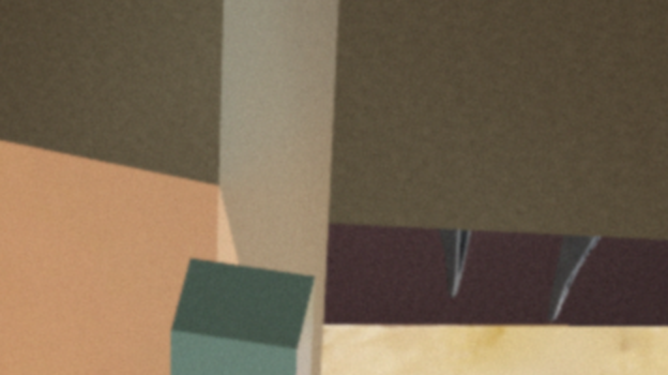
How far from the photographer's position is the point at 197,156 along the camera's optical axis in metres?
2.34

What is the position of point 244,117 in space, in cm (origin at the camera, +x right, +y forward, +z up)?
(-3.9, 224.1, 3.1)

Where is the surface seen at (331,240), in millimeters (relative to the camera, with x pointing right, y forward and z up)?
(-3, 4602, -48)

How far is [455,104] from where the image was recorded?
2001mm

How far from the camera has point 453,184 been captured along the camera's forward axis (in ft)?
6.67

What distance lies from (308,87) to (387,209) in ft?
0.20

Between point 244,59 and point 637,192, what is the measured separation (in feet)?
0.83

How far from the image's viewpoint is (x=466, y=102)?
200.0 cm

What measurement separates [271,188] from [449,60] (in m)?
0.22

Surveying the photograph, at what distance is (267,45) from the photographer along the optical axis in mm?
2154

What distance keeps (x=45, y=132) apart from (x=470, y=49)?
1.356 feet

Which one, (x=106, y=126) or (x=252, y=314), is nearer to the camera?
(x=252, y=314)

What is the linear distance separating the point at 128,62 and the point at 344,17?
0.35m

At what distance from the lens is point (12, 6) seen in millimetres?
2299

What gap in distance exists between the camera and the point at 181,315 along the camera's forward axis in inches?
79.21

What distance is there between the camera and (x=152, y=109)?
7.619 feet

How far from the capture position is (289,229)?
215.1 centimetres

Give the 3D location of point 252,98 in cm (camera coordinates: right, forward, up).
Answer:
(-3.5, 221.3, 3.8)

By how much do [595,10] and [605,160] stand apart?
0.264 feet
